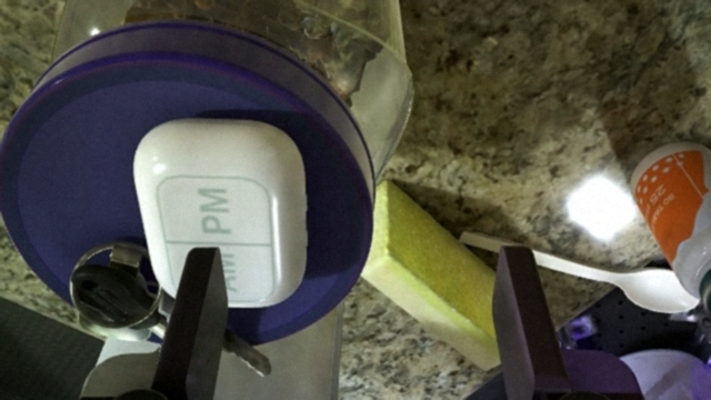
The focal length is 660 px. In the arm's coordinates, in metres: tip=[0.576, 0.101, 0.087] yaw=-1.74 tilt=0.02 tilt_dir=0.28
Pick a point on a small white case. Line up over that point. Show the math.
Small white case: pixel (246, 165)
Going straight down, the gripper lands at: (363, 107)
Offset right in the picture ≈ -0.029 m
Offset up in the picture ≈ 0.012 m (as if seen from straight overhead; perspective puts the point's pixel below the landing spot)
Picture right, in the arm's axes = (cos(yaw), sin(yaw)) = (cos(-1.74), sin(-1.74)) = (-0.168, -0.986)
Picture up, in the arm's axes = (-sin(yaw), cos(yaw)) = (0.986, -0.168)
Move = offset right × picture right + offset up × picture up = -0.029 × (-0.168, -0.986) + 0.012 × (0.986, -0.168) = (0.017, 0.027) m
Goal = tip + move = (0.576, 0.101) + (0.017, 0.027) = (0.593, 0.128) m
Length of the move = √(0.017² + 0.027²) = 0.032 m
Already lined up (within 0.02 m)? 0.032 ≥ 0.02, so no
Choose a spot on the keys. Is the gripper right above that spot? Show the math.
Keys: pixel (114, 288)
Going straight down, the gripper lands at: (363, 107)
Offset right in the picture ≈ -0.075 m
Offset up in the picture ≈ -0.037 m
Picture right, in the arm's axes = (cos(yaw), sin(yaw)) = (cos(-1.74), sin(-1.74)) = (-0.168, -0.986)
Picture up, in the arm's axes = (-sin(yaw), cos(yaw)) = (0.986, -0.168)
Move = offset right × picture right + offset up × picture up = -0.075 × (-0.168, -0.986) + (-0.037) × (0.986, -0.168) = (-0.024, 0.080) m
Goal = tip + move = (0.576, 0.101) + (-0.024, 0.080) = (0.552, 0.181) m
Length of the move = √((-0.024)² + 0.080²) = 0.084 m
Lined up (within 0.02 m)? 0.084 ≥ 0.02, so no
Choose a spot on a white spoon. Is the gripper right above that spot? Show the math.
White spoon: pixel (667, 296)
Going straight down, the gripper lands at: (363, 107)
Offset right in the picture ≈ 0.209 m
Offset up in the picture ≈ -0.222 m
Picture right, in the arm's axes = (cos(yaw), sin(yaw)) = (cos(-1.74), sin(-1.74)) = (-0.168, -0.986)
Picture up, in the arm's axes = (-sin(yaw), cos(yaw)) = (0.986, -0.168)
Move = offset right × picture right + offset up × picture up = 0.209 × (-0.168, -0.986) + (-0.222) × (0.986, -0.168) = (-0.254, -0.169) m
Goal = tip + move = (0.576, 0.101) + (-0.254, -0.169) = (0.322, -0.068) m
Length of the move = √((-0.254)² + (-0.169)²) = 0.305 m
Lined up (within 0.02 m)? 0.305 ≥ 0.02, so no
